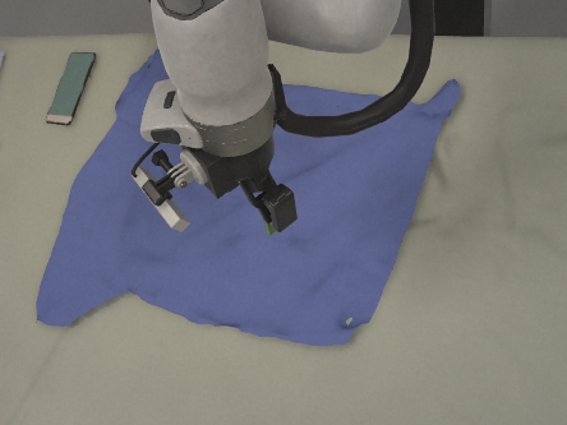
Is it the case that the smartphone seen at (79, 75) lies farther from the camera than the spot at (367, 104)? Yes
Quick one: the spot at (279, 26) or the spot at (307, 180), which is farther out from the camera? The spot at (307, 180)
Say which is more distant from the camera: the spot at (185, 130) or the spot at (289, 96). The spot at (289, 96)
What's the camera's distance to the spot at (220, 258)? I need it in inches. Approx. 37.3 inches
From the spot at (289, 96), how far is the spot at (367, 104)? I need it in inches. Approx. 5.6 inches
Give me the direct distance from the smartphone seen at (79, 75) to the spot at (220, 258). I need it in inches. Approx. 21.5 inches
